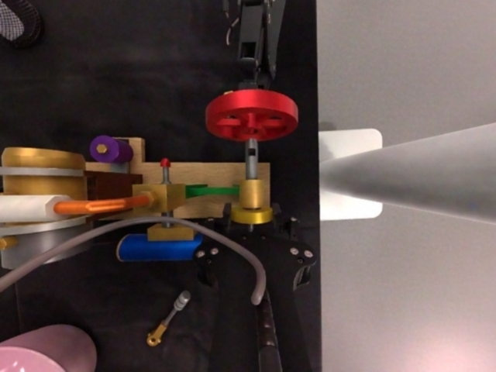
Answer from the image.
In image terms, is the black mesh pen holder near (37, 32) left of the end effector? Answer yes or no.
yes

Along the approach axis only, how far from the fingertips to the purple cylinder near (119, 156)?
approximately 7.4 centimeters

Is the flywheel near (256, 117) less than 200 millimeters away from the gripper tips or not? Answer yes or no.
yes

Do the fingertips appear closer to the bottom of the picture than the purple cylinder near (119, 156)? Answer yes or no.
yes

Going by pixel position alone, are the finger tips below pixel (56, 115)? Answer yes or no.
yes

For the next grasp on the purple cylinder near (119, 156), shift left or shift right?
left

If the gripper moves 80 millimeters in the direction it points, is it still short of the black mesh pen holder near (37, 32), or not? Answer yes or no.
yes

